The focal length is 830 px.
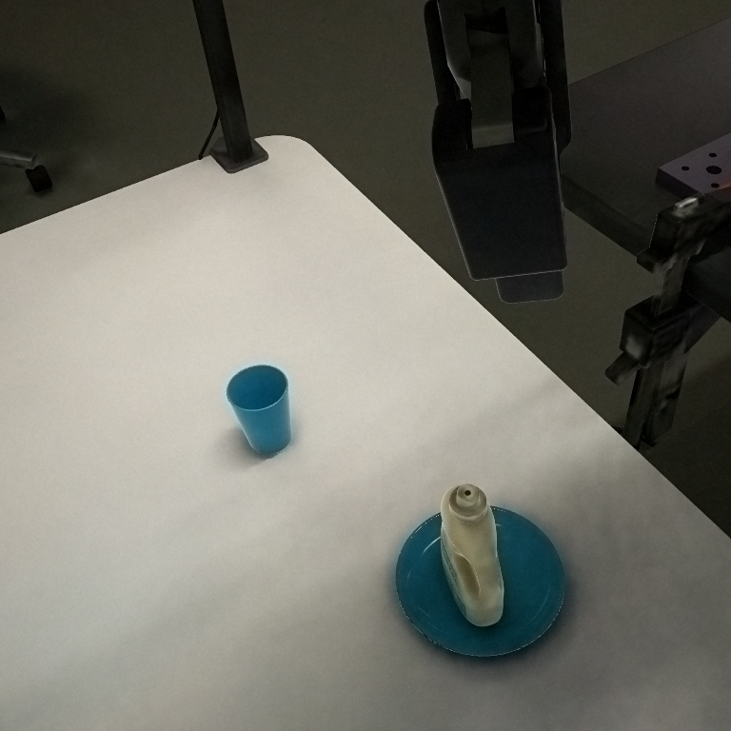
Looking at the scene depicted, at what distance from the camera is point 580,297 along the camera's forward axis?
5.275 feet

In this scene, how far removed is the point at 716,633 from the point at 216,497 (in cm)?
31.6

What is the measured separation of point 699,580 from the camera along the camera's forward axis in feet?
1.598

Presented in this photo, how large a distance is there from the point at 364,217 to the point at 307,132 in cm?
143.1

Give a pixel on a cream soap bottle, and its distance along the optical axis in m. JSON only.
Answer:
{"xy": [484, 598], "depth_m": 0.438}

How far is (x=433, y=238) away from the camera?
1.771m

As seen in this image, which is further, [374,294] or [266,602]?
[374,294]

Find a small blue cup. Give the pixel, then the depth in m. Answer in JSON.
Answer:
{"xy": [249, 400], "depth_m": 0.578}

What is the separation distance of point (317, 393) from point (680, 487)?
0.643 meters

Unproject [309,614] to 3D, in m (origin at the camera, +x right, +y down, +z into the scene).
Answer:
(-0.033, 0.148, 0.493)

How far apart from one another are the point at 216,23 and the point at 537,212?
2.005 feet

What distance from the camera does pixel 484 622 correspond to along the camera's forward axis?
462mm

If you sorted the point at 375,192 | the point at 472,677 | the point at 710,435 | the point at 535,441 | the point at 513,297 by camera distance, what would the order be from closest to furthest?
the point at 513,297 → the point at 472,677 → the point at 535,441 → the point at 710,435 → the point at 375,192

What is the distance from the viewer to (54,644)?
49.4 centimetres

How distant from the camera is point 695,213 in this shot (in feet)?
1.574

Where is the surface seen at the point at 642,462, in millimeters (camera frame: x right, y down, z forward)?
(183, 64, 547)

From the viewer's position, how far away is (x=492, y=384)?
23.83 inches

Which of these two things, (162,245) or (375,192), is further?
(375,192)

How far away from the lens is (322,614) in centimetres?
49.3

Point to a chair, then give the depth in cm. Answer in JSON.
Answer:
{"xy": [23, 159], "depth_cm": 196.7}
